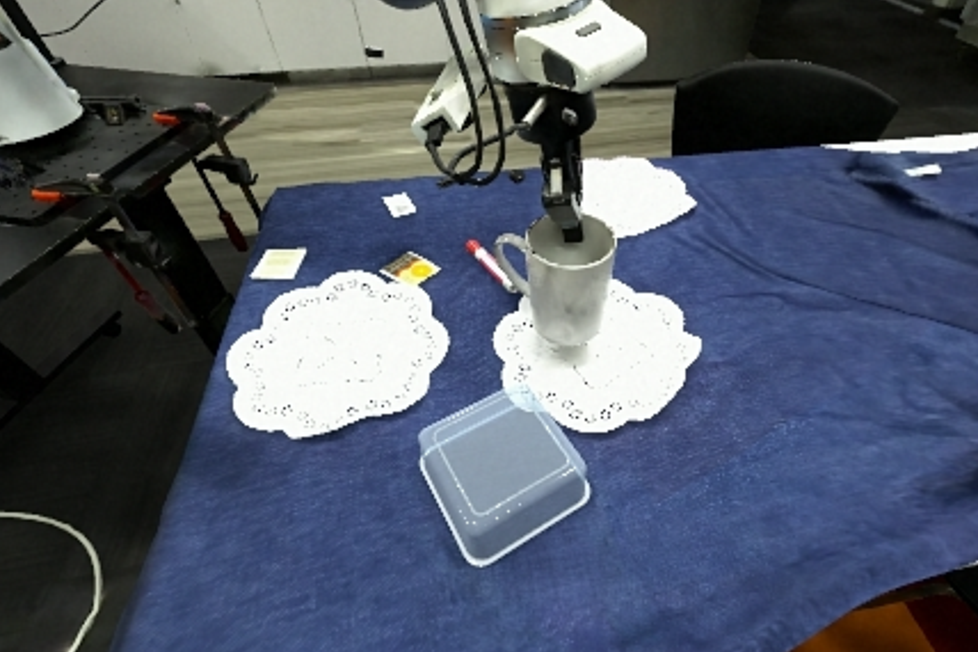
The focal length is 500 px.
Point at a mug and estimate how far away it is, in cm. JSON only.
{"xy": [563, 303], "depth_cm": 50.0}
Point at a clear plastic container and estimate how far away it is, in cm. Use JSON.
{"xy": [535, 479], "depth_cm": 43.5}
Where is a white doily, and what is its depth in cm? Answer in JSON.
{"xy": [316, 401], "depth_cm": 55.2}
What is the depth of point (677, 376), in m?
0.56
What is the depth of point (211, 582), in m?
0.43
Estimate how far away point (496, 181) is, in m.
0.88
